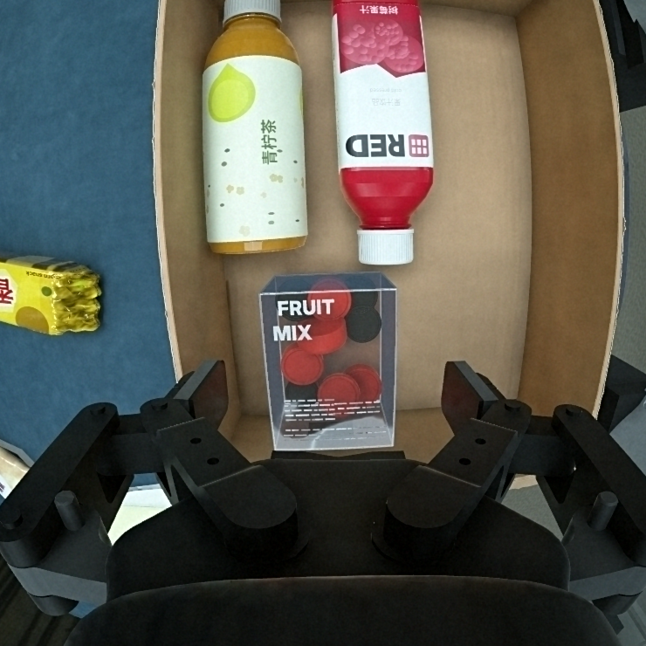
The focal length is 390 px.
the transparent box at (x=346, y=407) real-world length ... 12 cm
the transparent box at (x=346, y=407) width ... 8 cm
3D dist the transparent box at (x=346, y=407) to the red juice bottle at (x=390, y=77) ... 21 cm
